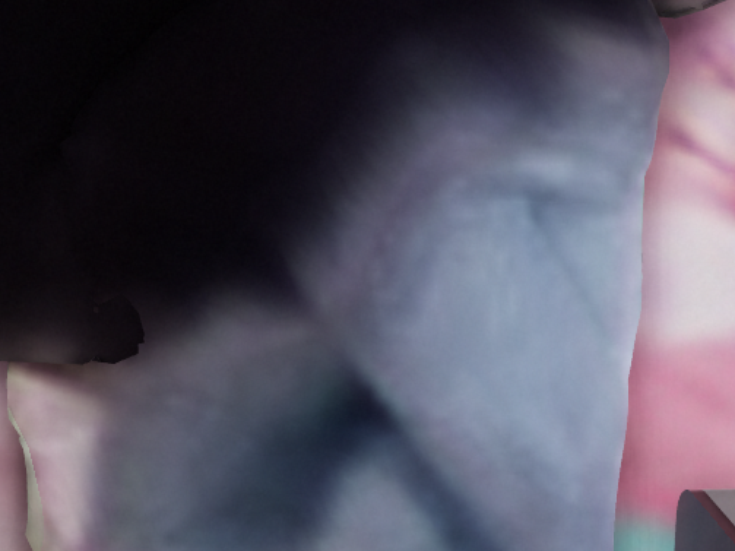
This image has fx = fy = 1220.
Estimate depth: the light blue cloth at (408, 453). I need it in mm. 152 mm
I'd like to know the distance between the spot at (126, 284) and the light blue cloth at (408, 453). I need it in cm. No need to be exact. 4 cm
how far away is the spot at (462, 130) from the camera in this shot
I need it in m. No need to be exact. 0.14 m
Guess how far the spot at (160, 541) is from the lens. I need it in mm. 153 mm
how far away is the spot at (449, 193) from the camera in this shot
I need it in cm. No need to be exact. 15 cm
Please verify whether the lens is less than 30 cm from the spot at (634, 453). Yes
